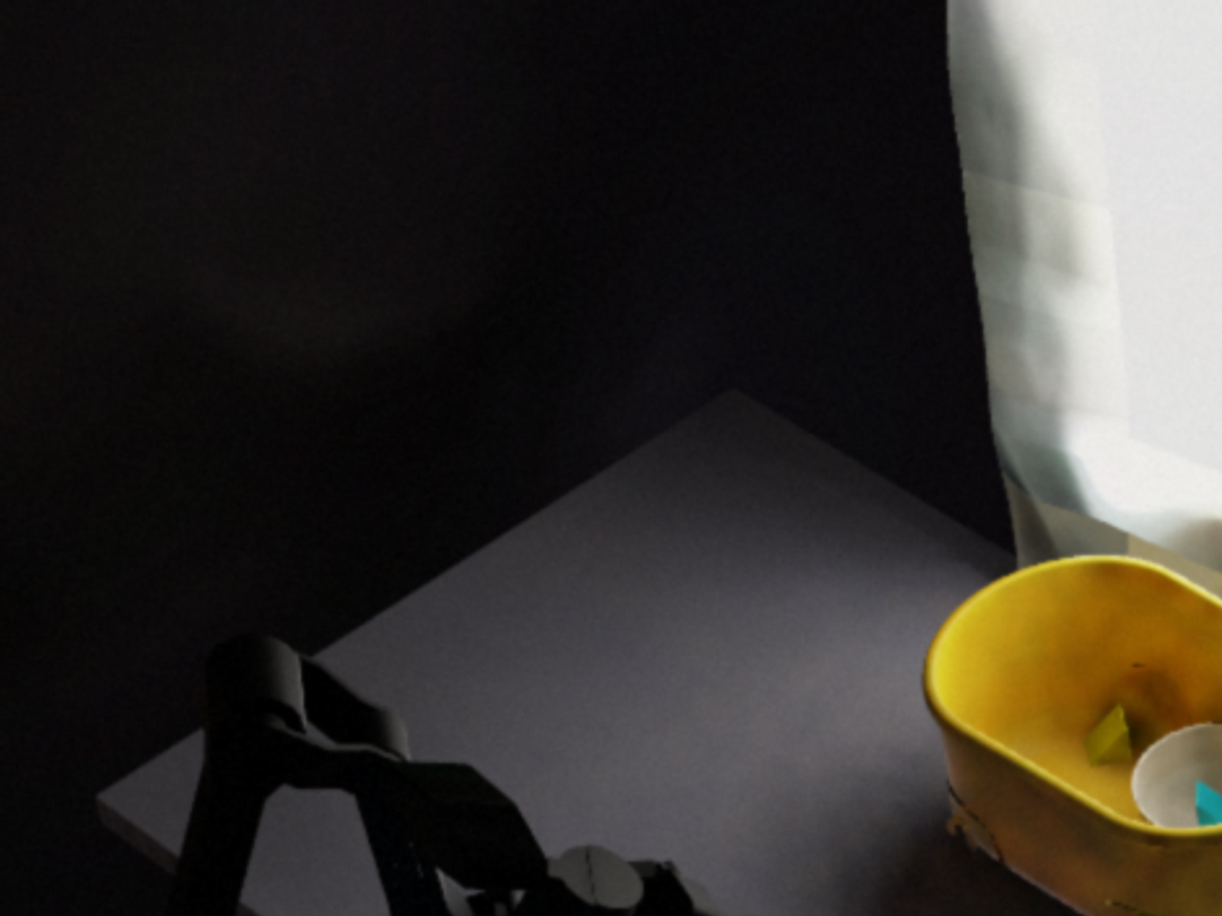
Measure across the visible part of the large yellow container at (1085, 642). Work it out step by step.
Actual size ≈ 23.2 cm
Edge pixels: (1056, 897), (1221, 600)
Apparent size = √((1221 - 1056)² + (897 - 600)²) = 340 px
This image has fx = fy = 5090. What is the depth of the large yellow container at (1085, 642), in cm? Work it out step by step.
Distance = focal length × actual size / apparent size = 5090 × 23.2 / 340 = 347.3 cm
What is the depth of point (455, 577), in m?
3.70
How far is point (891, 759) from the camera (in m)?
3.52
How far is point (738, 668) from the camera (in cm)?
360.4
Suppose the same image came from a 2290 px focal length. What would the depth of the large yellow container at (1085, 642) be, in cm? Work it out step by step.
Distance = focal length × actual size / apparent size = 2290 × 23.2 / 340 = 156.3 cm
